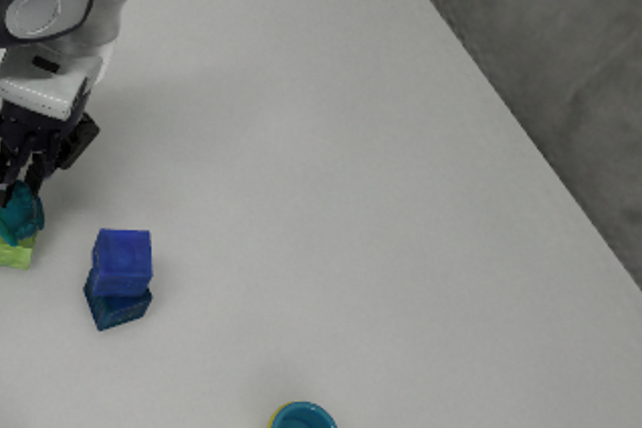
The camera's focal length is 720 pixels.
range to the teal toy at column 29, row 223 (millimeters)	757
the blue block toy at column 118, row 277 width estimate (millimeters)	62
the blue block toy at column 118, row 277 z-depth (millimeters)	735
